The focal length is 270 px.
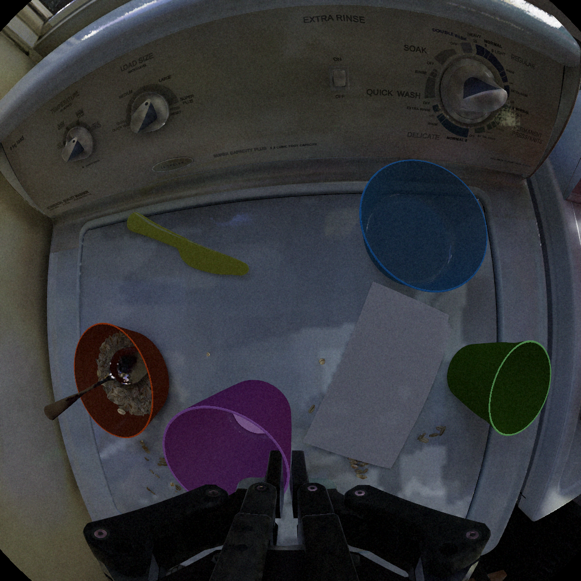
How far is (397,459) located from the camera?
0.22 m

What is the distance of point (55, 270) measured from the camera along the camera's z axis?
11.53 inches

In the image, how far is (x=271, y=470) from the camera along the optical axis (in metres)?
0.11

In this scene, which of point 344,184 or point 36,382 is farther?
point 36,382

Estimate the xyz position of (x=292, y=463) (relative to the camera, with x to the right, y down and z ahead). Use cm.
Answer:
(0.1, 8.5, 11.3)

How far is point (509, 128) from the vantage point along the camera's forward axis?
6.50 inches

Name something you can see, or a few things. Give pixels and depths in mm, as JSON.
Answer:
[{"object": "yellow plastic knife", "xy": [156, 231], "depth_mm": 265}, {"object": "white sheet", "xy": [370, 372], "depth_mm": 231}, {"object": "washer load size knob", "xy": [153, 109], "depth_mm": 169}, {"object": "metal spoon", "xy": [121, 363], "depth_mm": 242}, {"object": "bowl", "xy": [416, 230], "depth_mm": 241}, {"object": "green cup", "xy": [482, 374], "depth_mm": 161}]

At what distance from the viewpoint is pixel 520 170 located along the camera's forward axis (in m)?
0.20

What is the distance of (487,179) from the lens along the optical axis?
0.23 meters

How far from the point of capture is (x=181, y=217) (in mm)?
272

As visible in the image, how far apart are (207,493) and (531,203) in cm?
40.7

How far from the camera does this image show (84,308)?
0.28 metres

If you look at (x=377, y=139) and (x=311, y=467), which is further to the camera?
(x=311, y=467)

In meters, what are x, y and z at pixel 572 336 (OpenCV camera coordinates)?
(0.378, 0.061, 0.213)

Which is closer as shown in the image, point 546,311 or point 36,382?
point 546,311

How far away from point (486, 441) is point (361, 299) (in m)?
0.23

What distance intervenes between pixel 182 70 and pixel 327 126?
134 mm

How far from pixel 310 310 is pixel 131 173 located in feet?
0.78
